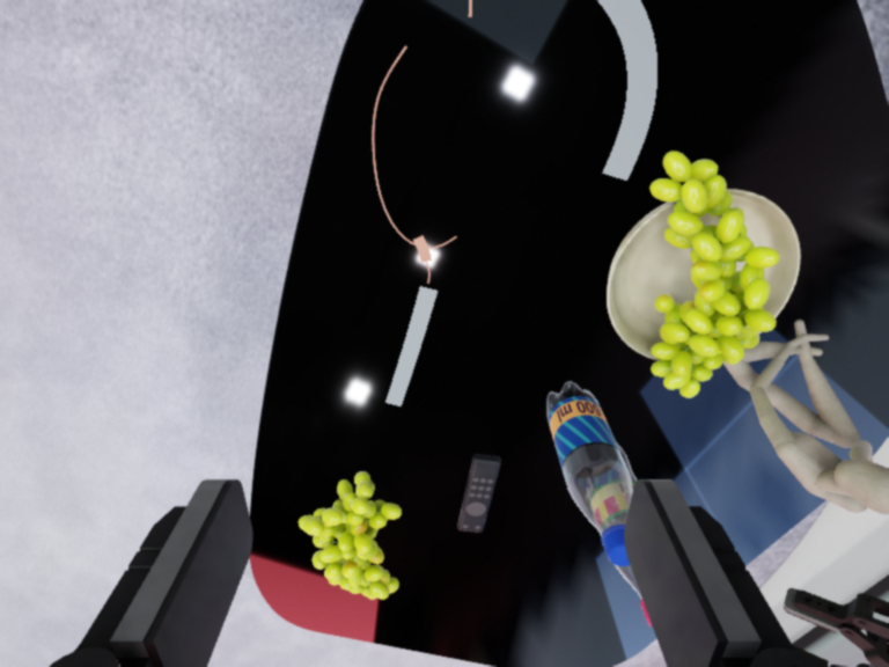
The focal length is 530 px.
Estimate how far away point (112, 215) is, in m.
0.927
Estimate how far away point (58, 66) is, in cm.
81.4
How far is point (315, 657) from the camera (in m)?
1.577
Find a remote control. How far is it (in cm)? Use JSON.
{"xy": [478, 488], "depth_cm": 72.0}
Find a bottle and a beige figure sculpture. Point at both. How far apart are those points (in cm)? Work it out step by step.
Bottle: at (583, 460), depth ≈ 52.7 cm
Beige figure sculpture: at (867, 488), depth ≈ 45.7 cm
Gap across the image ≈ 22.6 cm
Depth gap = 52.7 − 45.7 = 7.0 cm
Distance = √(gap across the image² + depth gap²) = √(22.6² + 7.0²) = 23.7 cm
